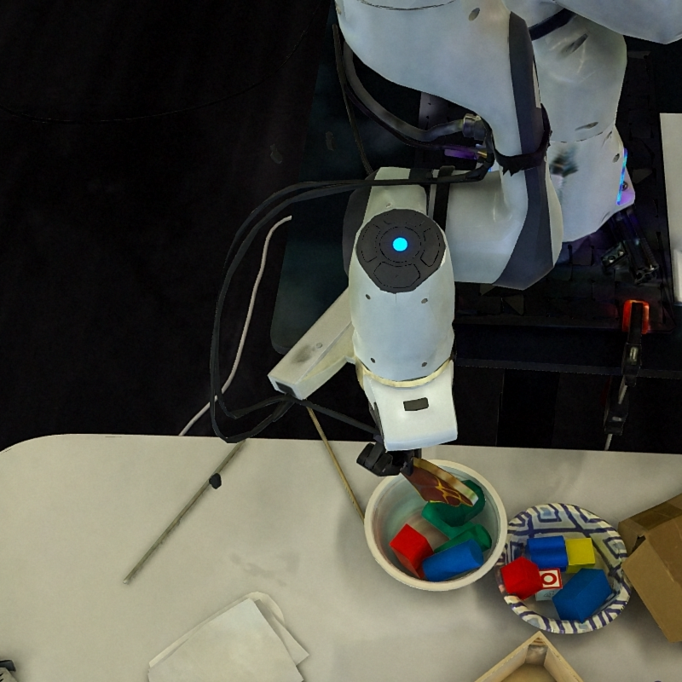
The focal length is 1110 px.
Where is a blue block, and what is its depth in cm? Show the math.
Pixel: (452, 561)
Edges: (424, 573), (481, 550)
Apparent size = sqrt((481 - 424)**2 + (573 - 550)**2) = 61 px
Real size ~ 6.6 cm
Depth = focal length * real size / apparent size = 1110 * 6.6 / 61 = 120.1 cm
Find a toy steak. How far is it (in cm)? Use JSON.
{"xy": [443, 489], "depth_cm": 112.7}
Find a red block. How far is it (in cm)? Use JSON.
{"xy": [529, 581], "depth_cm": 115.7}
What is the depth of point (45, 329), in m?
2.39
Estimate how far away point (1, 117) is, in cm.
277.6
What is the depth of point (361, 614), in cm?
120.9
